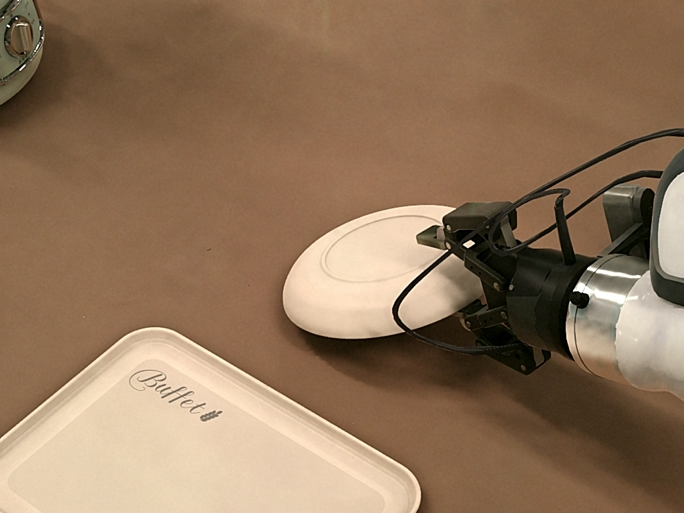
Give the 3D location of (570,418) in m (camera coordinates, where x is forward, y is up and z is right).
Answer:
(1.087, -0.130, 0.183)

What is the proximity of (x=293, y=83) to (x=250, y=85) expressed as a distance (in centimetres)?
4.6

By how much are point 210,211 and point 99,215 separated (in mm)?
107

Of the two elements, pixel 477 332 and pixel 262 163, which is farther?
pixel 262 163

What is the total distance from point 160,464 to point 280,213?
0.31m

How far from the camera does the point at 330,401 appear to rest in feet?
3.64

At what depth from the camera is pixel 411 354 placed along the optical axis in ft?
3.76

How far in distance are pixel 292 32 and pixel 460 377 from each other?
0.54m

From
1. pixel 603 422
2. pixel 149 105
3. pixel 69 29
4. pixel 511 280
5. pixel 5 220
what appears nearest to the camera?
pixel 511 280

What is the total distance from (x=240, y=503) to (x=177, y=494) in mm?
51

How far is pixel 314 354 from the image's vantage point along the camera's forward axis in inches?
45.27

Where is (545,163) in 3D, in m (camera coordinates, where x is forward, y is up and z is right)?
(1.323, 0.091, 0.199)

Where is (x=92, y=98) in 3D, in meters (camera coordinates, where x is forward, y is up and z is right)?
(1.434, 0.168, -0.265)

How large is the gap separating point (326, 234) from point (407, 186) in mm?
127

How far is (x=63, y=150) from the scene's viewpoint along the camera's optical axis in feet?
4.50

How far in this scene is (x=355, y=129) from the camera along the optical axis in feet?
4.51

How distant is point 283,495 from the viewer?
103.9cm

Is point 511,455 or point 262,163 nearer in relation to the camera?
point 511,455

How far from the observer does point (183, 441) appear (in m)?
1.08

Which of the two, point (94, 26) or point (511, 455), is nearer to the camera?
point (511, 455)

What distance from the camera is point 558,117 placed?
4.513 feet

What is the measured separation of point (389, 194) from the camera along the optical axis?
51.14 inches

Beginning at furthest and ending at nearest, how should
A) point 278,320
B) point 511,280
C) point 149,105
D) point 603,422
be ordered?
point 149,105, point 278,320, point 603,422, point 511,280
